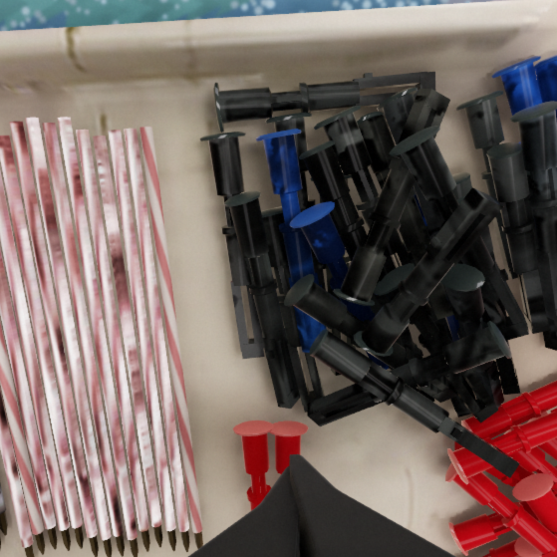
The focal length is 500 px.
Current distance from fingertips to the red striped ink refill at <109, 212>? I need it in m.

About 0.082 meters.

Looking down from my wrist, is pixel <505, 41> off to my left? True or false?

False

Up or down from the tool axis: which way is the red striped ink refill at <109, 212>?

In the tool frame, the vertical direction toward the red striped ink refill at <109, 212> is up.

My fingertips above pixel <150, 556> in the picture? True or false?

True.

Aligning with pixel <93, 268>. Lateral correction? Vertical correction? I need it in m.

Jog 0.052 meters to the left and 0.052 meters up.

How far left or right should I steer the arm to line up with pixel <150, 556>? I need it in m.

Roughly 0.043 meters to the left for pixel <150, 556>.

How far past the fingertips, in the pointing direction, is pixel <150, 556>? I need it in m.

0.019 meters ahead.

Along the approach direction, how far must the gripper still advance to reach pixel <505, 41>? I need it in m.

Estimated 0.009 meters.

